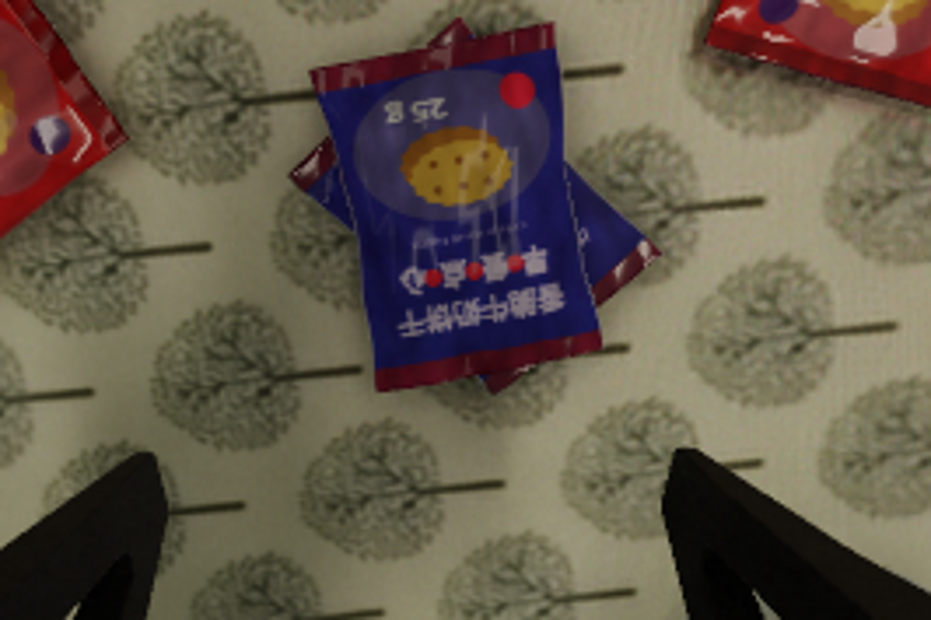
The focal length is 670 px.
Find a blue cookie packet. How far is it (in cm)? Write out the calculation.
Position in the image: (495, 295)
Endpoints: (431, 45), (496, 374)
Apparent span = √((496 - 431)² + (374 - 45)²) = 335 px
Physical span ≈ 9.7 cm
Distance from the camera = focal length · physical span / apparent span = 670 · 9.7 / 335 = 19.4 cm
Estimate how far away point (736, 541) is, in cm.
8.7
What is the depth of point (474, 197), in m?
0.186
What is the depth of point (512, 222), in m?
0.188
